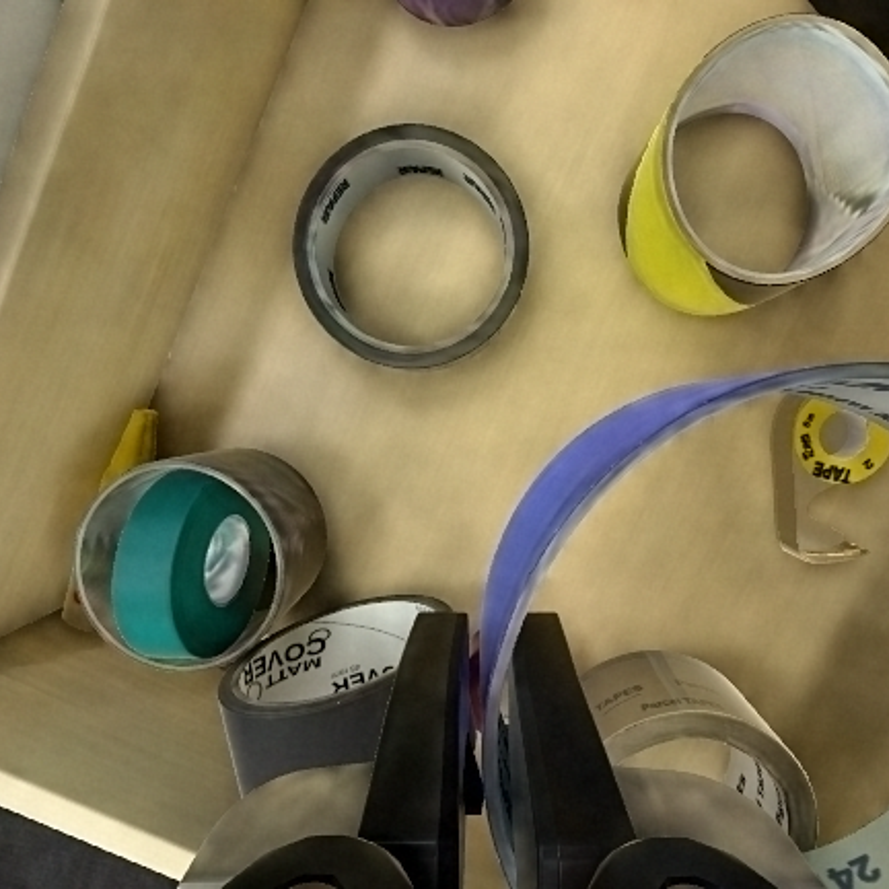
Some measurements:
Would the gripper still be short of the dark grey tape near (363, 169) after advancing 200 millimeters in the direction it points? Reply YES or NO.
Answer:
NO
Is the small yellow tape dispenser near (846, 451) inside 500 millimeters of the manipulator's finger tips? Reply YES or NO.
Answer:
YES
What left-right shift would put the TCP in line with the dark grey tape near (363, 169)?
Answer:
Left 50 millimeters
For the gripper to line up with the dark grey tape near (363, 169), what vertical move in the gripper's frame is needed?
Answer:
Up 134 millimeters
